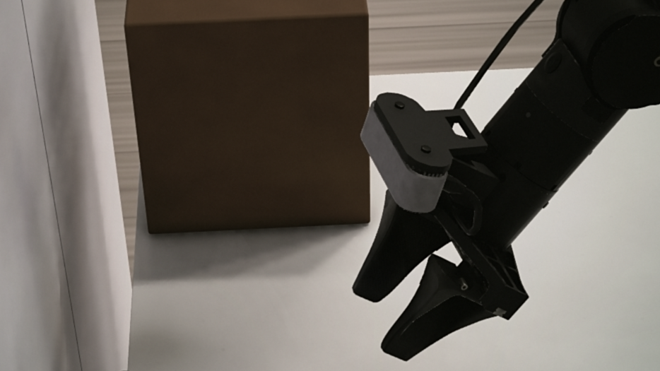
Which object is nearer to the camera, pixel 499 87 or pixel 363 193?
pixel 363 193

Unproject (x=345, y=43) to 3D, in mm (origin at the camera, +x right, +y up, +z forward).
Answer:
(13, 117, 1283)

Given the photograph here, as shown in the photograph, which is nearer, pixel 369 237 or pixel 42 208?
pixel 42 208

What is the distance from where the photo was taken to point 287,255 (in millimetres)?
1367

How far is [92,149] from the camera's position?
1.62 metres

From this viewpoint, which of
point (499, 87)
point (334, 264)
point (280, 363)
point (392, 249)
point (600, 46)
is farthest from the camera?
point (499, 87)

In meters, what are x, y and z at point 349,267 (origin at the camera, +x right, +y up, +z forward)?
(0.017, -0.071, 1.352)

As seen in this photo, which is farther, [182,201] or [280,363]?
[182,201]

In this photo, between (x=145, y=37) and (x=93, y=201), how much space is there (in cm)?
37.8

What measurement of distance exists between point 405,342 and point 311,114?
16.73 inches

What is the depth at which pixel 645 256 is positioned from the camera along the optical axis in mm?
1356

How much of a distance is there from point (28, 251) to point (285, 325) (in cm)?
23.0

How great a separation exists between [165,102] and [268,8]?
4.71 inches

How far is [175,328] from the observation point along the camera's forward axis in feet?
4.25

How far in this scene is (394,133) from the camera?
86.0 cm

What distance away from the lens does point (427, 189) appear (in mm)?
846

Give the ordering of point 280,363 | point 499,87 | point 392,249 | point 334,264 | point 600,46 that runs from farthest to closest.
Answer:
1. point 499,87
2. point 334,264
3. point 280,363
4. point 392,249
5. point 600,46

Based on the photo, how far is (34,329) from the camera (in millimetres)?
1202

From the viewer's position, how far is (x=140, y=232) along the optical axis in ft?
4.58

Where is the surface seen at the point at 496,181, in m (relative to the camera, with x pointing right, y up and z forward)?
(0.096, 0.002, 0.894)

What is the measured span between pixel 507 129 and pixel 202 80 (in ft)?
1.50

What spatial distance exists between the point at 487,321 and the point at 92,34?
0.60m

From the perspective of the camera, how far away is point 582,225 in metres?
1.39
